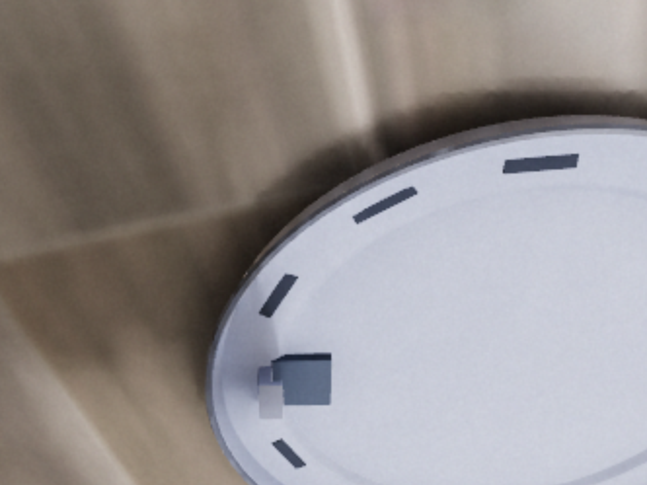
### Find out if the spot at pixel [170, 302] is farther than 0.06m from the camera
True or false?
true

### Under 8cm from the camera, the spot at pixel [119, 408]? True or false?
false

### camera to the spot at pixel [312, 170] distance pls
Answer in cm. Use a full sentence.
From the lens, the spot at pixel [312, 170] is about 10.9cm away.

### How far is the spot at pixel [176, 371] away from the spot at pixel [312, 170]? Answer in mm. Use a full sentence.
A string stretched from the spot at pixel [176, 371] to the spot at pixel [312, 170] would measure 52mm.

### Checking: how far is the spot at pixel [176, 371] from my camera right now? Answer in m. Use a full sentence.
From where the picture was taken, the spot at pixel [176, 371] is about 0.136m away.

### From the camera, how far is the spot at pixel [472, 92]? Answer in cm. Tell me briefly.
The depth of the spot at pixel [472, 92] is 10.2cm.

